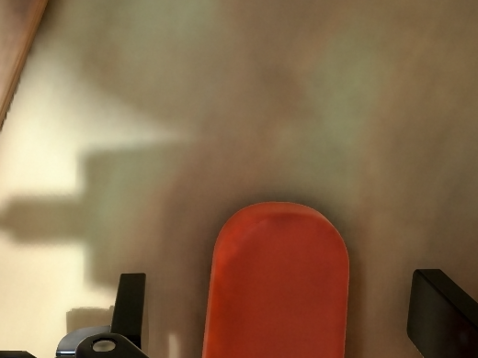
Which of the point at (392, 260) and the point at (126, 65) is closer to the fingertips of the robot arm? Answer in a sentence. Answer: Of the point at (126, 65) and the point at (392, 260), the fingertips are closer to the point at (392, 260).
